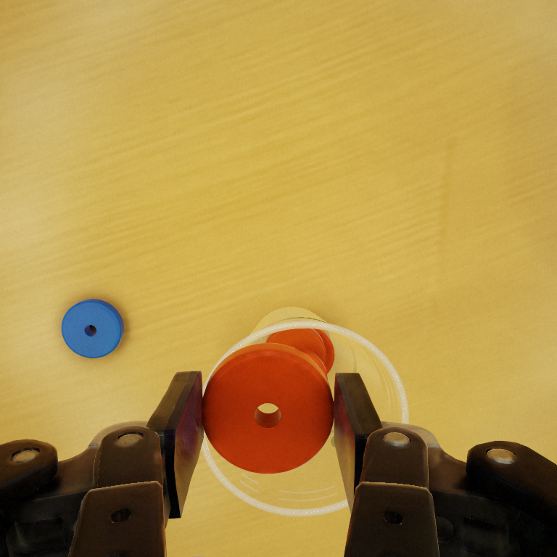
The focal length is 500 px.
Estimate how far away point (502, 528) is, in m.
0.09
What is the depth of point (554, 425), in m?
0.35
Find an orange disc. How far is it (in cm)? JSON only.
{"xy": [304, 428], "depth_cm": 14.3}
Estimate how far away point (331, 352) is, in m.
0.31
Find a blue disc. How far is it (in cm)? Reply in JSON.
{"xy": [104, 325], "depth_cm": 31.9}
